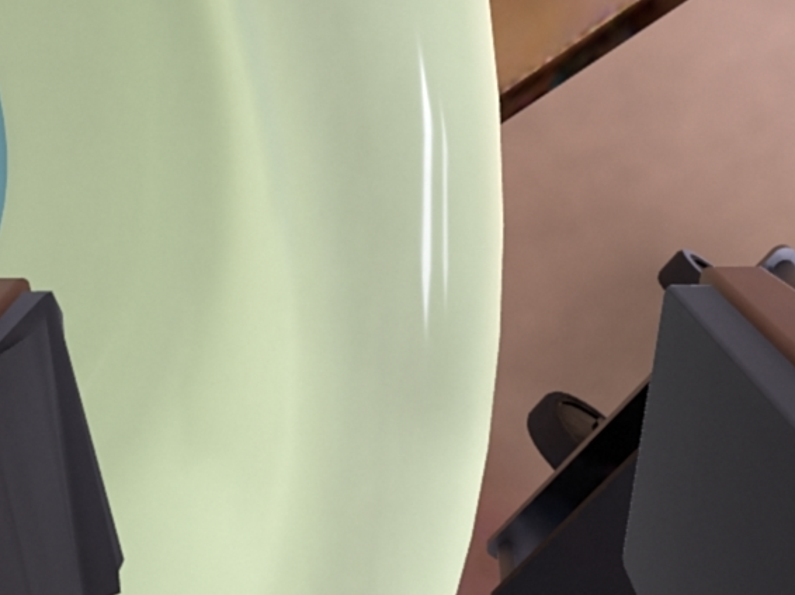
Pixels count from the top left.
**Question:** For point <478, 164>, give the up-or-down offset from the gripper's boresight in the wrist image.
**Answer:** up: 18 millimeters

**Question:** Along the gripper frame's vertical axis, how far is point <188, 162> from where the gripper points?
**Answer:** down: 11 millimeters

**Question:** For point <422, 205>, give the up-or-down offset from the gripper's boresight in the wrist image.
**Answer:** up: 16 millimeters

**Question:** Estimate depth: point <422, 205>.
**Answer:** 70 millimeters

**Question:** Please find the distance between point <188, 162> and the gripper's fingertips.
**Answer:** 140 millimeters

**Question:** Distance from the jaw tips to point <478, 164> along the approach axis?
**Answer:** 12 millimeters

